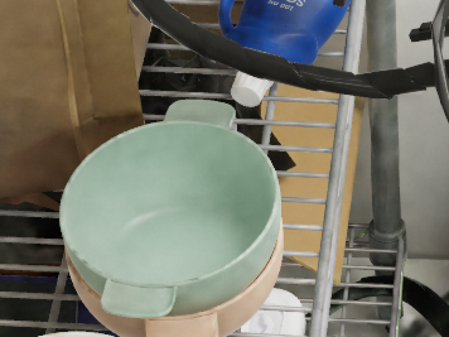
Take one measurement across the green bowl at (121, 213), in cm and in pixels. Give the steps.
Real size ≈ 12.2 cm
Opposite edges: (78, 272), (270, 161)
Size in pixels = √((270 − 78)² + (272 − 161)²) = 222 px
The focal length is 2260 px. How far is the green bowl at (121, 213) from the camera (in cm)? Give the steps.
Distance from the camera = focal length × real size / size in pixels = 2260 × 12.2 / 222 = 124.2 cm
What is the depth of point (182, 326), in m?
1.20
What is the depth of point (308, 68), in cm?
83.7
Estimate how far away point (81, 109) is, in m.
1.29
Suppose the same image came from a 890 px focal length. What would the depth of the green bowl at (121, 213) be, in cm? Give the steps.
Distance from the camera = focal length × real size / size in pixels = 890 × 12.2 / 222 = 48.9 cm
